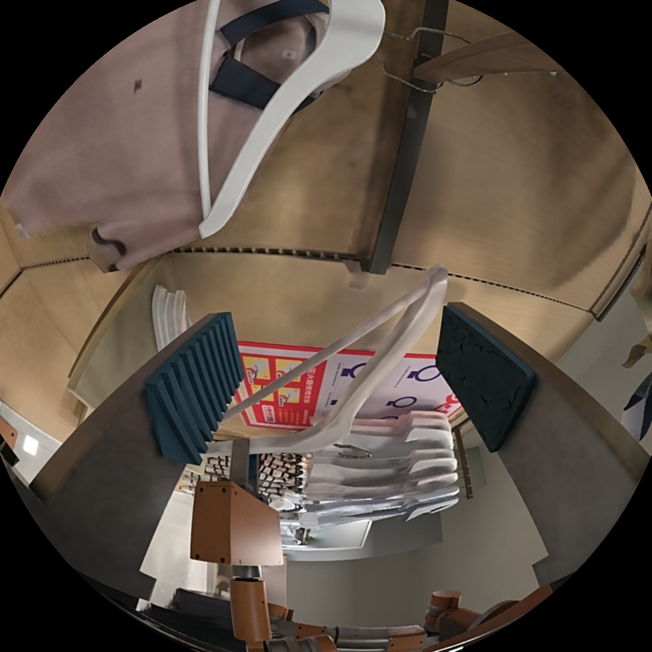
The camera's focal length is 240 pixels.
Out of the white hanger seen at (333, 57) and pixel (537, 309), closest to the camera is the white hanger seen at (333, 57).
Between pixel (189, 147) and pixel (217, 249), the one more in the foreground is pixel (189, 147).
Ranking pixel (176, 179) and pixel (519, 276) by depth, the farther comes out as pixel (519, 276).
Between pixel (519, 276) and the white hanger seen at (333, 57), the distance is 57.6 cm.
Comparing pixel (435, 173) and pixel (71, 398), the smaller distance from the camera belongs to pixel (435, 173).
From pixel (189, 147) to pixel (217, 249) it is 22.5 cm.
